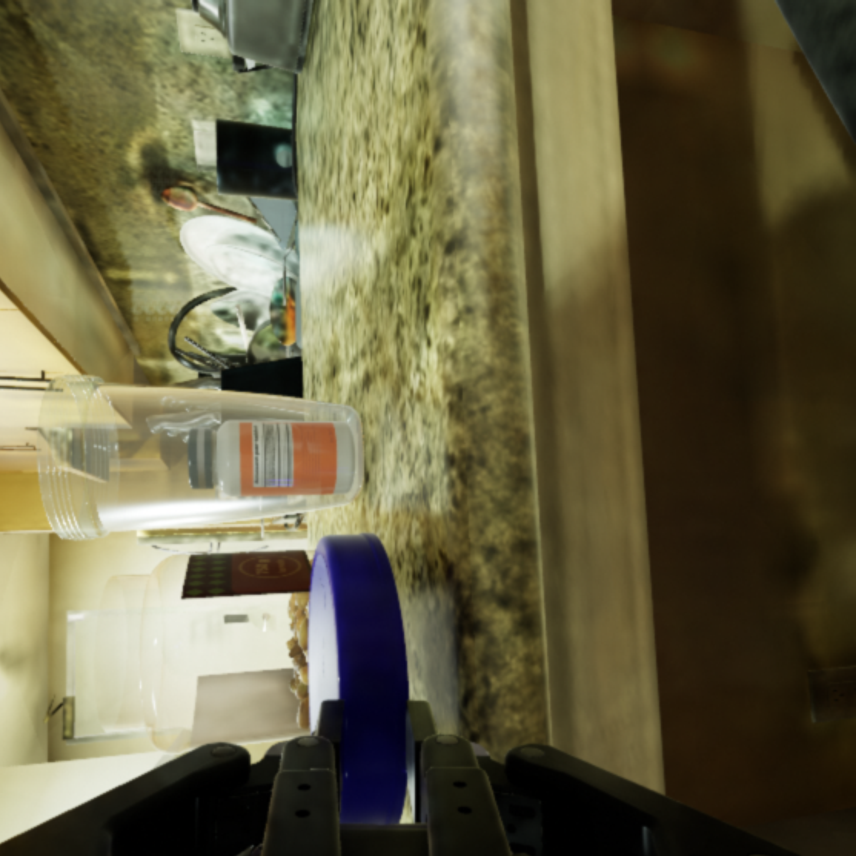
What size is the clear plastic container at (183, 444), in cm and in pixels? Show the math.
Real size: about 18.4 cm
Opposite edges: (37, 457), (363, 457)
Size in pixels = 363 - 37 = 326 px
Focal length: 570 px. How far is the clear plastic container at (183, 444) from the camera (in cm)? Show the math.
Depth = focal length * real size / size in pixels = 570 * 18.4 / 326 = 32.2 cm
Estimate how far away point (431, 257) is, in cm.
23.9
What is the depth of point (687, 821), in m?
0.098
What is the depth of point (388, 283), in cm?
30.7
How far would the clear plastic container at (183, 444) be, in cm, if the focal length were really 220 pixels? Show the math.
Depth = focal length * real size / size in pixels = 220 * 18.4 / 326 = 12.4 cm
